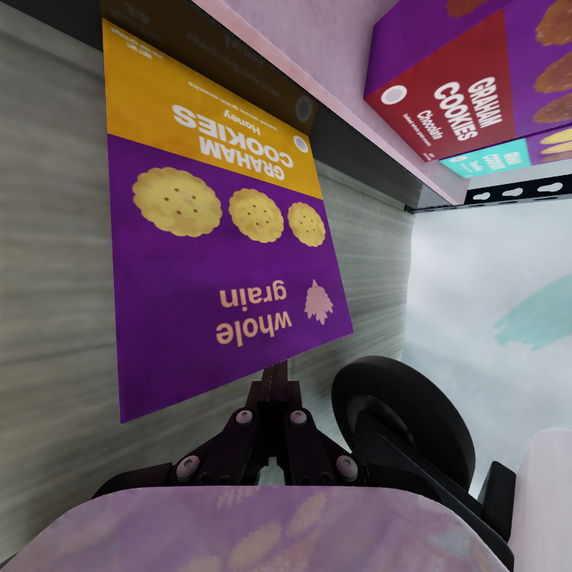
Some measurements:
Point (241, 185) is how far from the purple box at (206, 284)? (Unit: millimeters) 67
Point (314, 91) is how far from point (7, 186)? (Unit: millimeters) 196
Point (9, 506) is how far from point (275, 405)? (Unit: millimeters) 233
